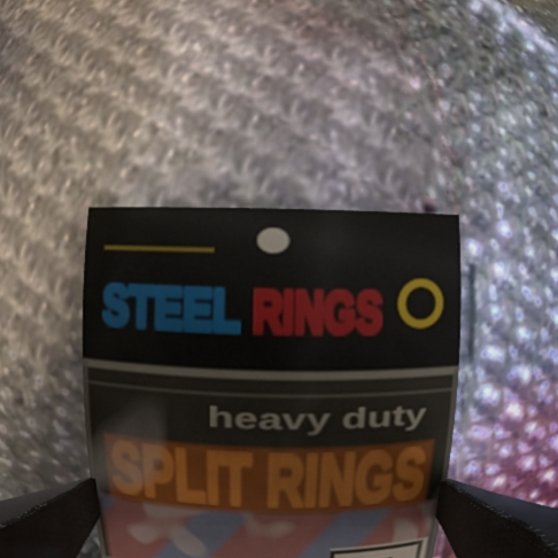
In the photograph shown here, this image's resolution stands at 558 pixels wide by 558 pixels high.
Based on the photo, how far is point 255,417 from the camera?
6.6cm

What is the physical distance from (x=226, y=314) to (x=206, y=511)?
0.123ft

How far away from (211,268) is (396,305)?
3.2 cm

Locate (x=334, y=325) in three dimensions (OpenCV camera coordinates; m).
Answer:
(0.009, 0.008, 0.067)

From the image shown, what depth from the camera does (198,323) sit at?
66 millimetres

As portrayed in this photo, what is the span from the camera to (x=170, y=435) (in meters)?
0.065

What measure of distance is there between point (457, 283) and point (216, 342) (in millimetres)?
44

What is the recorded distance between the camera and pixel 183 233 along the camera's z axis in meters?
0.067

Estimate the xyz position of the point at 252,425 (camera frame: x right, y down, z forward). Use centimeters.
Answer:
(-0.5, 2.5, 6.6)

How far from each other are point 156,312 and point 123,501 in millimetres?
38

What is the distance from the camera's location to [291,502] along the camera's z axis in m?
0.065

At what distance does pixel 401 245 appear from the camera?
0.067 metres

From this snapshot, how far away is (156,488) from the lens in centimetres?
6.5

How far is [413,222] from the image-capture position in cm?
6.8

